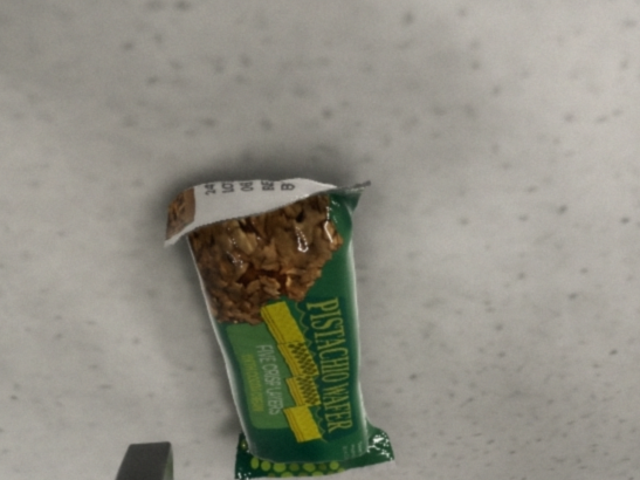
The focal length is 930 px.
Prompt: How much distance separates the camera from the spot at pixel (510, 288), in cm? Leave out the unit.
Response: 28.4

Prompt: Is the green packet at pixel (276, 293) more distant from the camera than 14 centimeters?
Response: yes

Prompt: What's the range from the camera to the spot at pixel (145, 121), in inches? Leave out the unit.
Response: 9.0

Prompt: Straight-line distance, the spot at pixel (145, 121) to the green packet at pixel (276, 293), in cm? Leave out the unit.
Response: 5.5

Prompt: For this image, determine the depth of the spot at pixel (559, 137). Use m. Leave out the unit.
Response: 0.243

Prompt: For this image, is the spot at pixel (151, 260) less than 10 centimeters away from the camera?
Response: no

